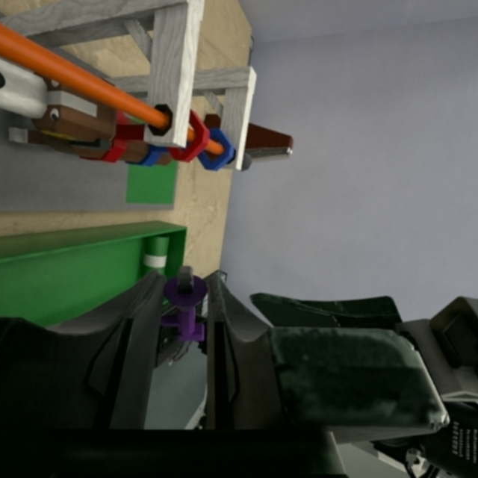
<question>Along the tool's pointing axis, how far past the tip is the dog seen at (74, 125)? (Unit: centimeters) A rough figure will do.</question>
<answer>7 cm or so.</answer>
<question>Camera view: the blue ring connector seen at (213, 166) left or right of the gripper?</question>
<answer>My answer: right.</answer>
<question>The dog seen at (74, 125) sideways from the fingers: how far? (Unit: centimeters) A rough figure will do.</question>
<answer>Probably 7 cm to the left.</answer>
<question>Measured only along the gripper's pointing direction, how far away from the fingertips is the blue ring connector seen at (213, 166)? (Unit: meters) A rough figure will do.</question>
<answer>0.13 m more.</answer>
